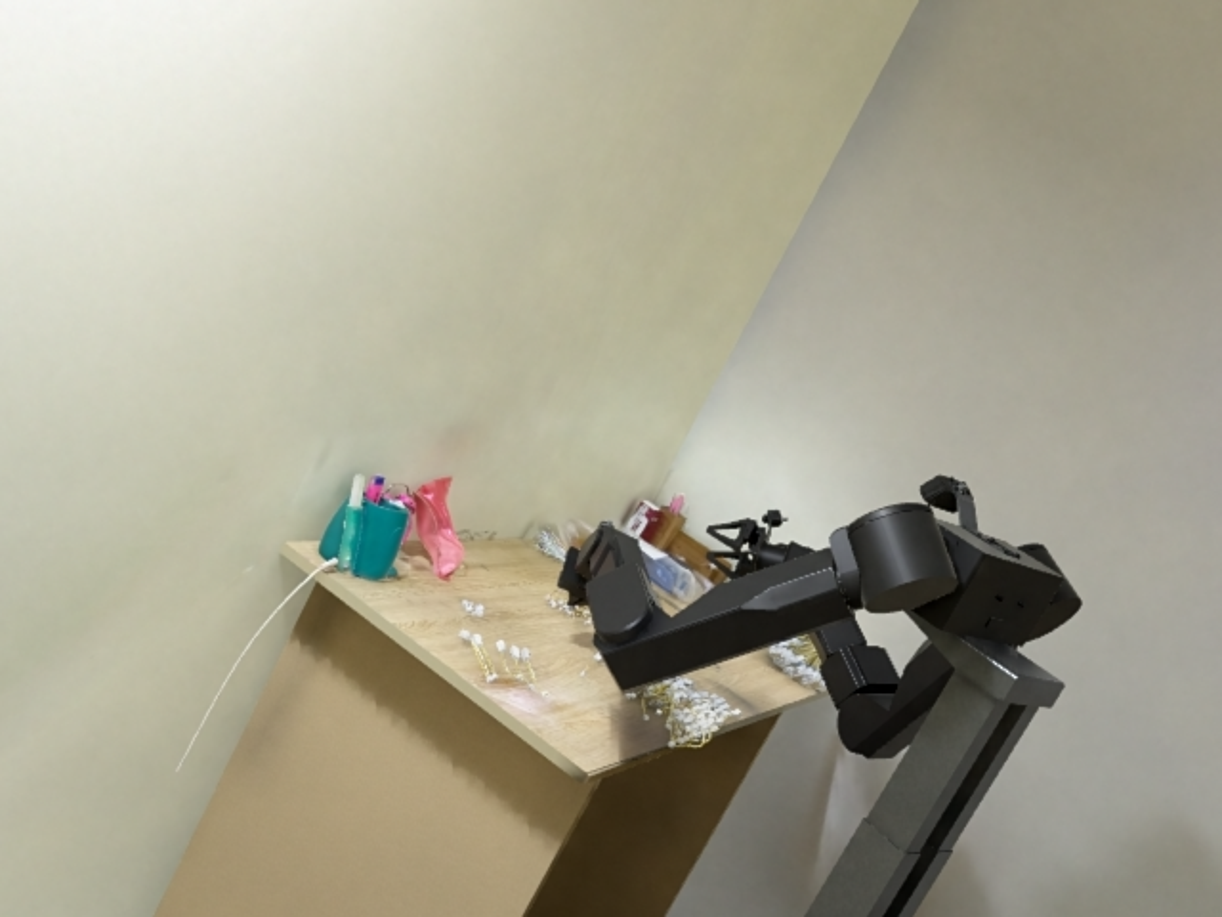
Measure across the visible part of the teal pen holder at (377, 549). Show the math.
True span ≈ 11.6 cm
Edge pixels: (326, 525), (400, 544)
Span in pixels = √((400 - 326)² + (544 - 525)²) = 76 px
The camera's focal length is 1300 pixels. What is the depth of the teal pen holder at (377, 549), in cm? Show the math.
Depth = focal length · true span / span in pixels = 1300 · 11.6 / 76 = 198.4 cm
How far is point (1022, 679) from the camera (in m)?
1.667
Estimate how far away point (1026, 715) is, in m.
1.758
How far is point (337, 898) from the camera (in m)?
2.024
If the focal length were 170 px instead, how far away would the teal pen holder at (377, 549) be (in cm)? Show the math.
Depth = focal length · true span / span in pixels = 170 · 11.6 / 76 = 25.9 cm
